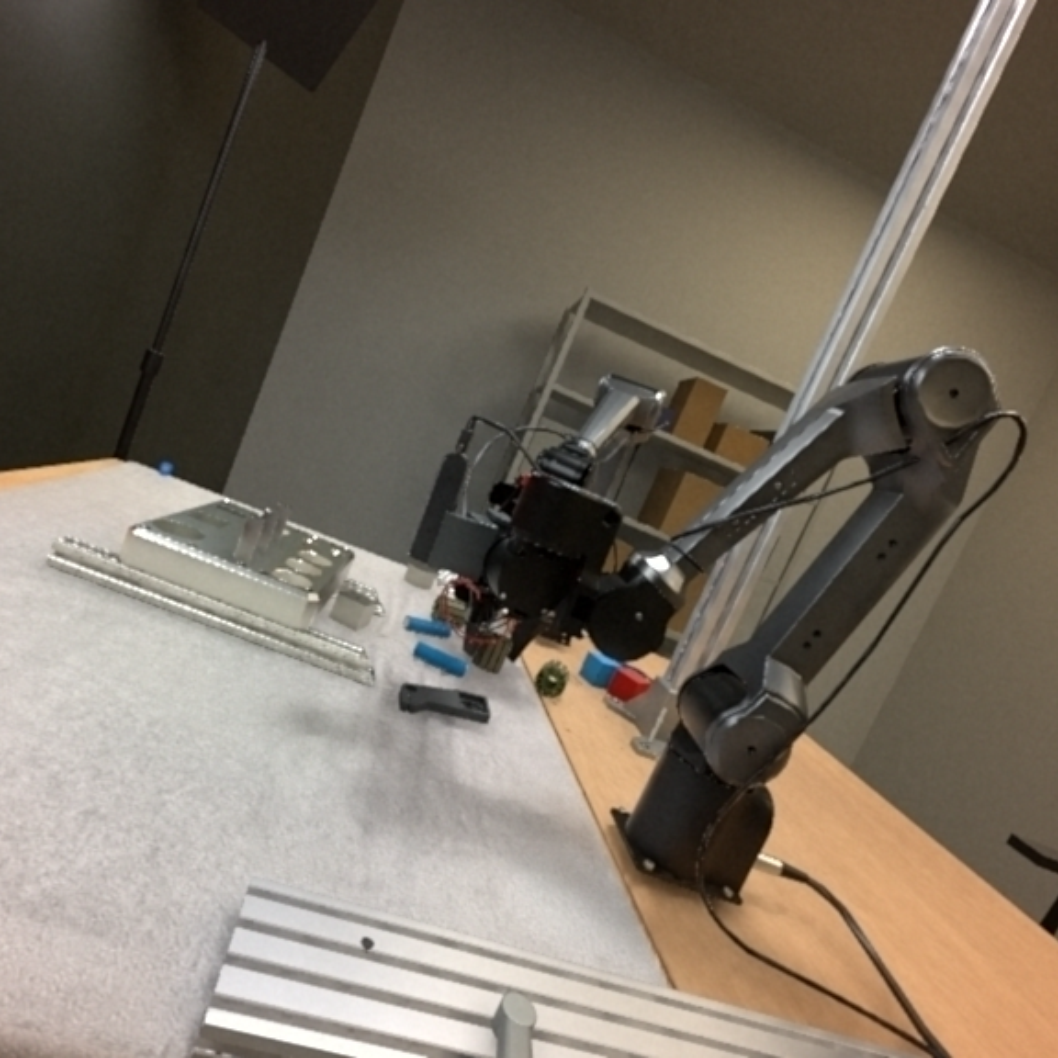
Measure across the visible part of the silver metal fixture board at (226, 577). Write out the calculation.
Real size ~ 11.5 cm
Edges: (209, 624), (252, 510)
Size in the image = sqrt((252 - 209)**2 + (624 - 510)**2) = 122 px
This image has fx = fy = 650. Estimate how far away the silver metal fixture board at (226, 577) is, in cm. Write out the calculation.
Distance = focal length * real size / size in the image = 650 * 11.5 / 122 = 61.3 cm
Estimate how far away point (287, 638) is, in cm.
62.8
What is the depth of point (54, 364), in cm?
142.7
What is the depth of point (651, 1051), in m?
0.316
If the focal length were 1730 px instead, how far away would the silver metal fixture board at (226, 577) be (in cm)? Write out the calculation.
Distance = focal length * real size / size in the image = 1730 * 11.5 / 122 = 163.1 cm
